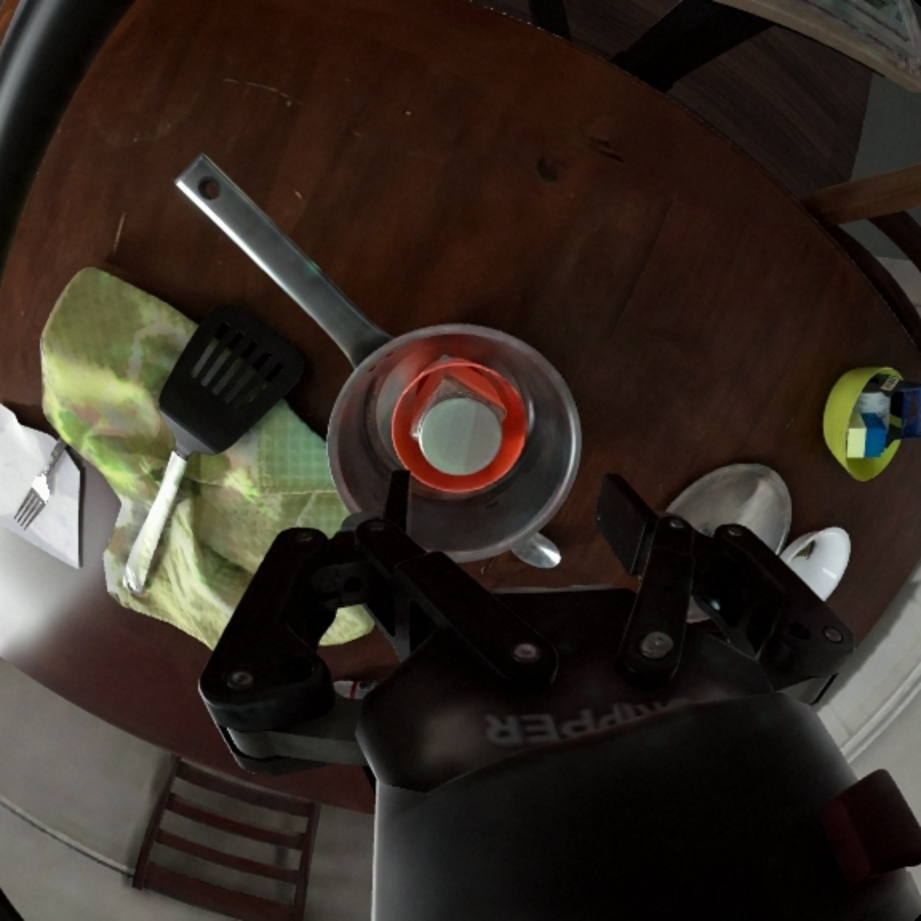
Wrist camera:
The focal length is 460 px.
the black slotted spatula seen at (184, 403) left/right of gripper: left
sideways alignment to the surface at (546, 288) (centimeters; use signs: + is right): 5.6
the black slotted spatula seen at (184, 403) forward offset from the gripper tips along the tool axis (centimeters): 12.5
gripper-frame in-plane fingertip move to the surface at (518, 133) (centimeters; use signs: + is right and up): [3.6, 18.7]
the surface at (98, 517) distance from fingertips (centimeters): 42.9
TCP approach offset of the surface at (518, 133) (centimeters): 18.0
